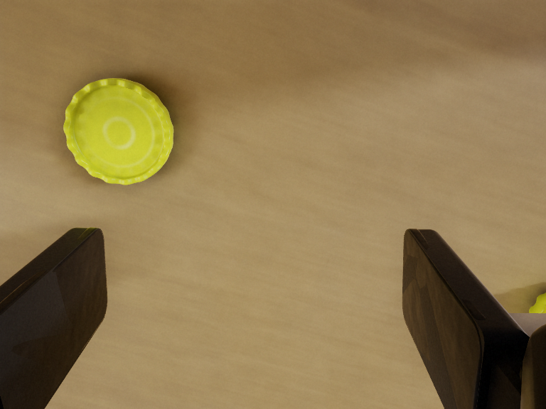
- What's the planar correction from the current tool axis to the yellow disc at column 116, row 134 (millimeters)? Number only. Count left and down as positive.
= 44, -23
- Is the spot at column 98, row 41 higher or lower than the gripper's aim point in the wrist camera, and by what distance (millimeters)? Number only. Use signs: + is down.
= -49
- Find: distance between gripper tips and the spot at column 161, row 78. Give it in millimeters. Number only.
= 65
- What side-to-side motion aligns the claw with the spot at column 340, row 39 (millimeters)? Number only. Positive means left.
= -24
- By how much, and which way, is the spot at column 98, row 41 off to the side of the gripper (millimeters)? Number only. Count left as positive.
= 48
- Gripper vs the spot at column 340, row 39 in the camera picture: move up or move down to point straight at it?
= up
